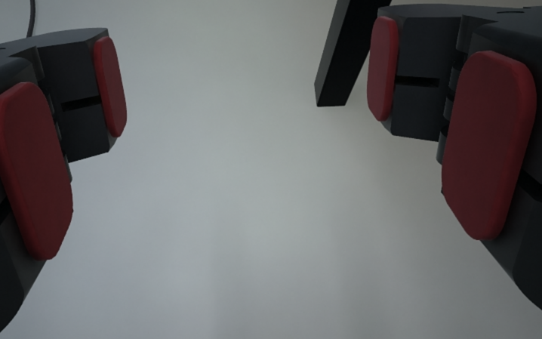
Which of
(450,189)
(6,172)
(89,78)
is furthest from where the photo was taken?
(89,78)

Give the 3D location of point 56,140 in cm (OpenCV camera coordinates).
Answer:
(-5.0, -0.7, 8.7)

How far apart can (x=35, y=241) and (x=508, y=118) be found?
8.6 cm

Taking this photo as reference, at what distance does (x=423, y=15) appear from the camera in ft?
0.420

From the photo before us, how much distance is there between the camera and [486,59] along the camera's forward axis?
0.079 meters

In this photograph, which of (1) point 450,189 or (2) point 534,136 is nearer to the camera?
(2) point 534,136

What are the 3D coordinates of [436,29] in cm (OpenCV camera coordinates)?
(4.8, -4.1, 12.4)

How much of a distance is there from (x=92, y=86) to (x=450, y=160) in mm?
106

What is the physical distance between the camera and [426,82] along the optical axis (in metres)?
0.136

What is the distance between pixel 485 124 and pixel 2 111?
0.086 meters

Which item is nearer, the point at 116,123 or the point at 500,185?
the point at 500,185

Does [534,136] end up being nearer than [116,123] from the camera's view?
Yes

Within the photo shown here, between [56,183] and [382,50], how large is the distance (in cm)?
11.2

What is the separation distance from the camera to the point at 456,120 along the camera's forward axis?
0.302ft

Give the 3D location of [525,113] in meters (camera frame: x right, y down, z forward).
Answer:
(0.039, -0.009, 0.068)

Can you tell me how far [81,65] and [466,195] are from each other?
0.112m

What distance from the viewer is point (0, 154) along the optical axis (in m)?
0.062

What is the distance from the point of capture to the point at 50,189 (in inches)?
3.14

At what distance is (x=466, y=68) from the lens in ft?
0.287

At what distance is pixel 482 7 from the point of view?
138mm

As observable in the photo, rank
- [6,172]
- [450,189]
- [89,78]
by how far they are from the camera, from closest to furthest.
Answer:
[6,172], [450,189], [89,78]

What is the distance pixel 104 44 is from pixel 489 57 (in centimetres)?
11.3

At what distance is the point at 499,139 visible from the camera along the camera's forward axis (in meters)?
0.074
